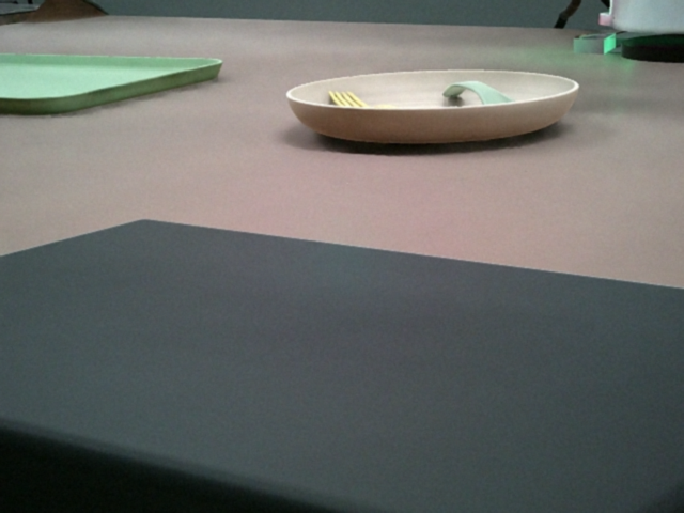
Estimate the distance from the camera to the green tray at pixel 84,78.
59.8 in
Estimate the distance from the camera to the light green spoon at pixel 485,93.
46.7 in
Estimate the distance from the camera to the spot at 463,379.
11.6 in
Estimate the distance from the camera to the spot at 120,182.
40.5 in
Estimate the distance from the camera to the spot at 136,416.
11.1 in
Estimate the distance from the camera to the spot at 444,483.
9.7 in
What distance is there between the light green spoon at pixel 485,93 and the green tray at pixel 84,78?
18.4 in
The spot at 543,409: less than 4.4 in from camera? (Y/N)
N
